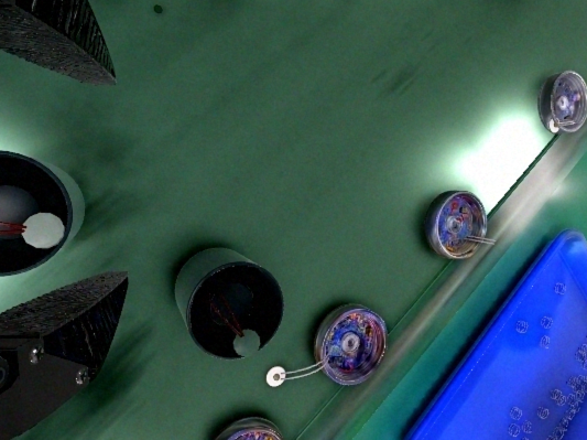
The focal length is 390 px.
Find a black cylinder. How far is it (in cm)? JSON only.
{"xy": [246, 309], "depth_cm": 26.8}
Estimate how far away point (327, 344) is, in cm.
35.4
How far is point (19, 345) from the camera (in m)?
0.107
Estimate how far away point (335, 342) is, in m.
0.357
